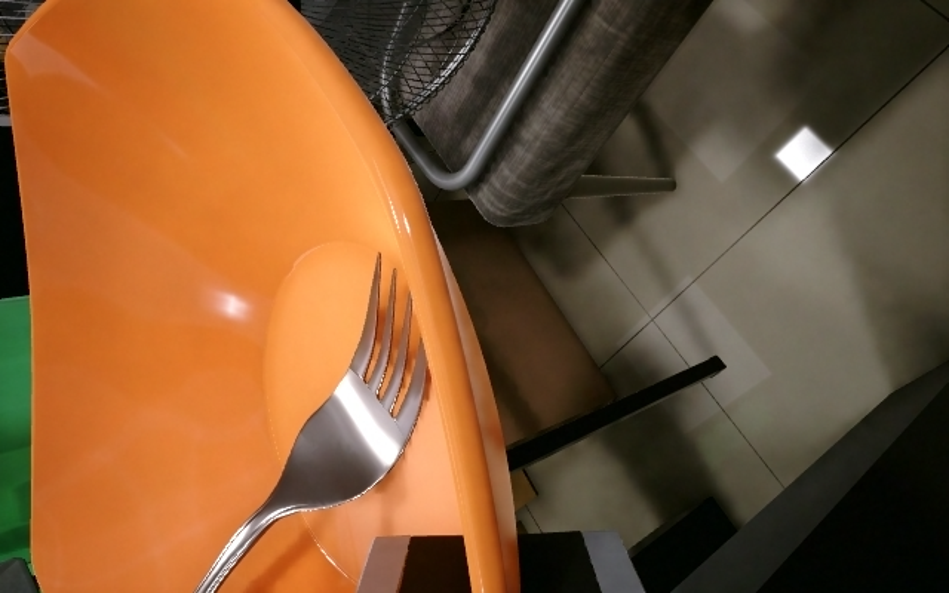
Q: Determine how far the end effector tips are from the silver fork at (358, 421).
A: 76 mm.
